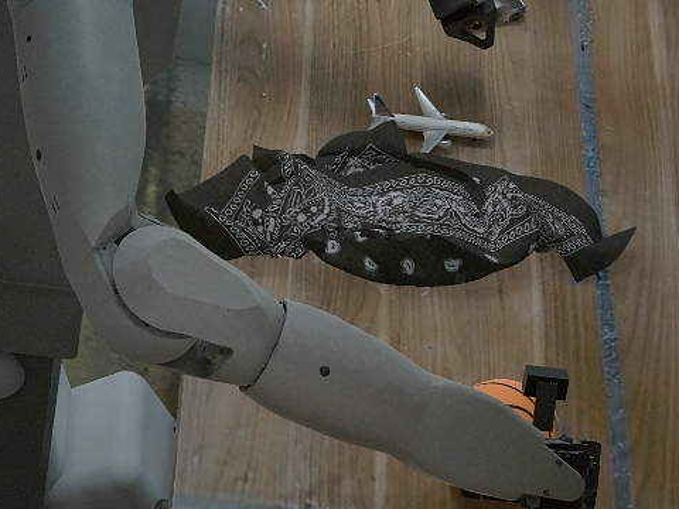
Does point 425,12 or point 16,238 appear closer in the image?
point 16,238

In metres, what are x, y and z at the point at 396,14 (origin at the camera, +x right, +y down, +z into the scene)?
(0.071, -0.299, 3.920)

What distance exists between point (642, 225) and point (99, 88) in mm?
1006

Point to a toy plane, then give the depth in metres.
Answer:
(433,127), 3.739 metres

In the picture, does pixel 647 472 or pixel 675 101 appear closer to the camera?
pixel 647 472

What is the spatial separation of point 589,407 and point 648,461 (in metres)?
0.095

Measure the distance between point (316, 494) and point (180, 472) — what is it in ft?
0.474

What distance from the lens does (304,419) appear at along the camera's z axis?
2898mm

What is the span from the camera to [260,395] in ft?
9.469

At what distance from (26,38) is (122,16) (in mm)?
92

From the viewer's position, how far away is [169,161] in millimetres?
4973

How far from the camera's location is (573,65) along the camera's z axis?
3899 mm

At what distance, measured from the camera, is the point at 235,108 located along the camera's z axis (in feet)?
12.271

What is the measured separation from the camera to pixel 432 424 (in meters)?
2.911

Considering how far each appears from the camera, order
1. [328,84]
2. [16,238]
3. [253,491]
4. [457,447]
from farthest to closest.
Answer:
1. [328,84]
2. [16,238]
3. [253,491]
4. [457,447]

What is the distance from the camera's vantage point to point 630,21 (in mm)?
3982

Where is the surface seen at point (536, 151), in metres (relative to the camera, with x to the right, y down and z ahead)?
(0.237, -0.123, 3.766)

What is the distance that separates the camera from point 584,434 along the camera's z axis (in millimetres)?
3427
